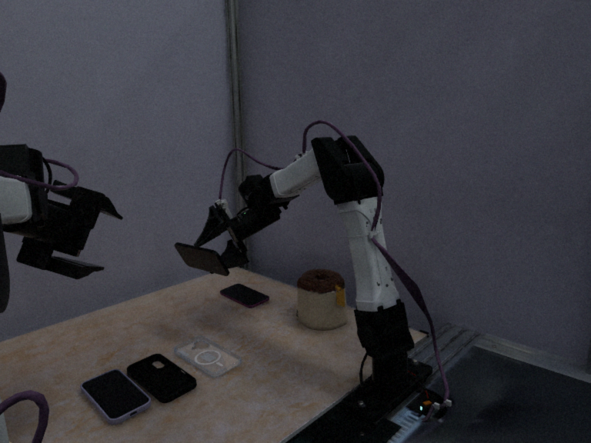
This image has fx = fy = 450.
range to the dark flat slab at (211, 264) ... 98.2cm.
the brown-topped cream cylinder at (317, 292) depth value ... 102.7cm.
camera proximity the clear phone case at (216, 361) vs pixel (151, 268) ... The clear phone case at (216, 361).
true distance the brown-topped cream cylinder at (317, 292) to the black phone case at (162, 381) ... 37.3cm.
